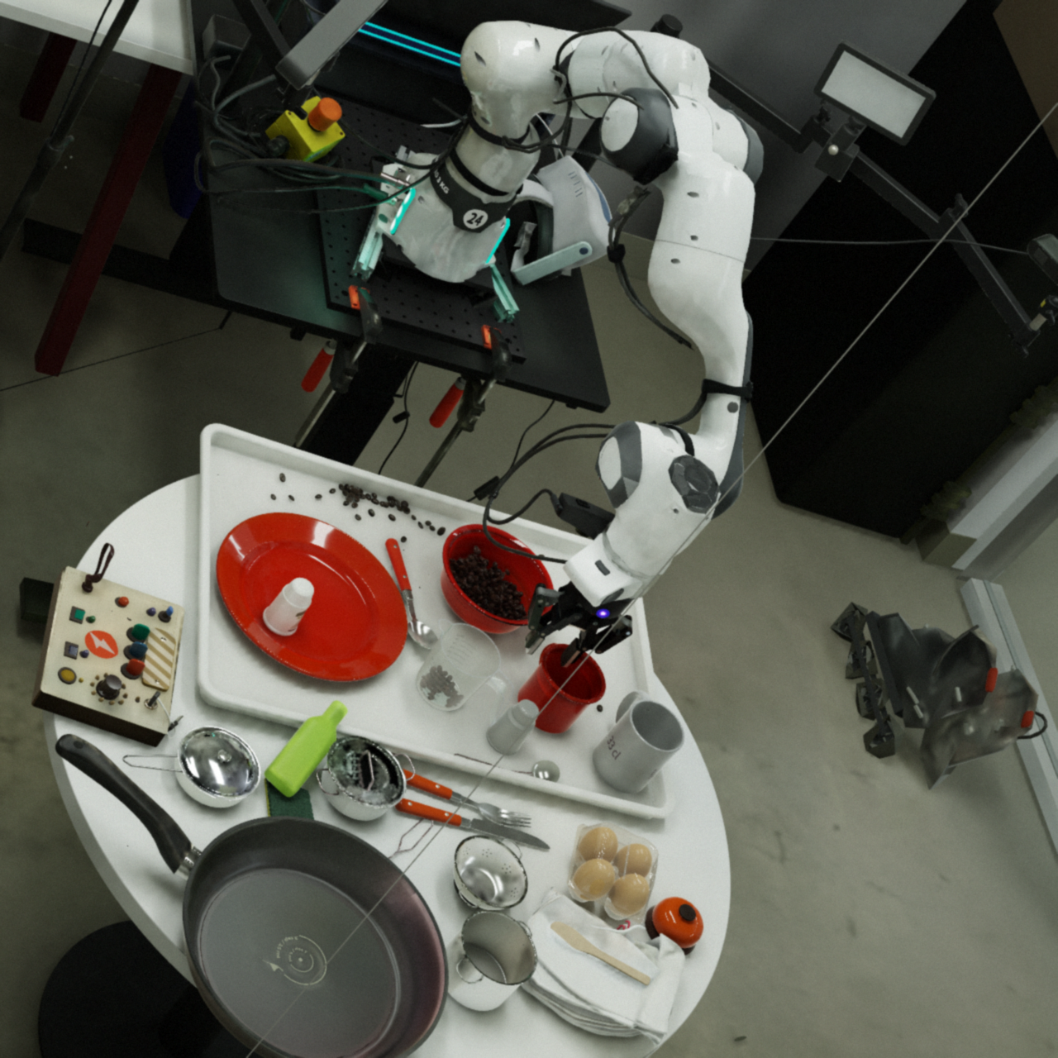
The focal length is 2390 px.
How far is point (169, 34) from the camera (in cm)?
359.0
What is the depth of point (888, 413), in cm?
469.6
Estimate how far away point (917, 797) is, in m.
4.512
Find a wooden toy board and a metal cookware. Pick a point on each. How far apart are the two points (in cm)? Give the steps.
Wooden toy board: pixel (85, 667), depth ≈ 267.9 cm
Metal cookware: pixel (375, 779), depth ≈ 277.3 cm
Gap in the image plane ≈ 34.6 cm
Depth gap = 277.3 - 267.9 = 9.4 cm
Total distance = √(gap in the image plane² + depth gap²) = √(34.6² + 9.4²) = 35.9 cm
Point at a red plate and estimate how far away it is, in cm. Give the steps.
Position in the image: (334, 643)
Opposite edges: (227, 534), (395, 660)
Apparent span = √((395 - 227)² + (660 - 534)²) = 210 px
Real span ≈ 25.8 cm
Distance = focal length × real span / apparent span = 2390 × 25.8 / 210 = 293.6 cm
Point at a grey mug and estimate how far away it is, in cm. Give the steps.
Position in the image: (645, 737)
Opposite edges: (604, 781), (666, 706)
Apparent span = √((666 - 604)² + (781 - 706)²) = 97 px
Real span ≈ 12.2 cm
Distance = focal length × real span / apparent span = 2390 × 12.2 / 97 = 300.6 cm
